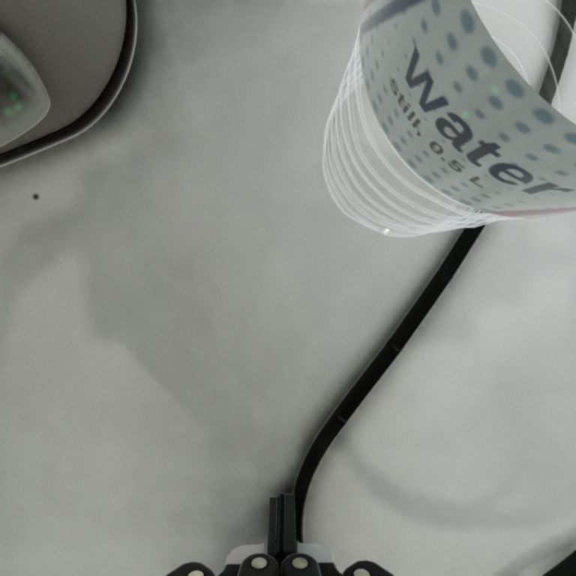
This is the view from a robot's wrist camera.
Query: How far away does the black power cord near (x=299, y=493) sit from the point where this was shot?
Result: approximately 0.179 meters
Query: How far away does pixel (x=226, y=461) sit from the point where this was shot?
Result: approximately 0.184 meters
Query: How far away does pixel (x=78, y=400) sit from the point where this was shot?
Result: approximately 0.181 meters
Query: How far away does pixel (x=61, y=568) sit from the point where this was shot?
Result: approximately 0.186 meters
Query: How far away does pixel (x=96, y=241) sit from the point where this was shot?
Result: approximately 0.177 meters
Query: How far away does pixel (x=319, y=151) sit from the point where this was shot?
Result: approximately 0.176 meters
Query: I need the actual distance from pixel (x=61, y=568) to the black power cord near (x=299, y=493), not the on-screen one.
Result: approximately 0.107 meters
